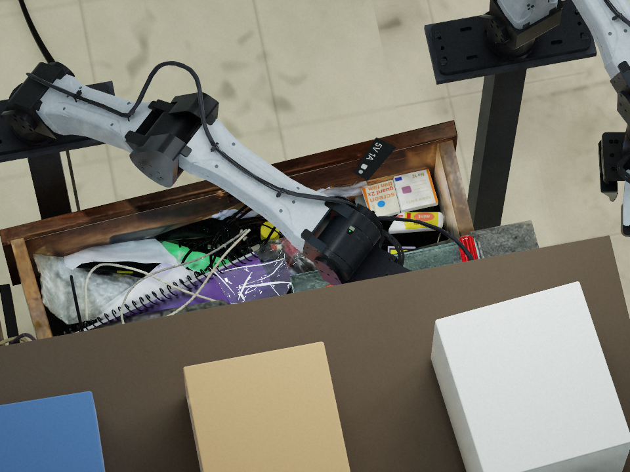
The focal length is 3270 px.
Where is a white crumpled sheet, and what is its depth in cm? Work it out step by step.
Pixel: (147, 249)
Edge pixels: (63, 256), (168, 251)
Apparent size = √((168 - 63)² + (256 - 251)²) = 105 px
Physical size ≈ 13.8 cm
Depth = focal length × physical size / apparent size = 3270 × 13.8 / 105 = 429.8 cm
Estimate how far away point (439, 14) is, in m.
5.112
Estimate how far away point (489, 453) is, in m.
3.307
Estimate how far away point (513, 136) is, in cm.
448.8
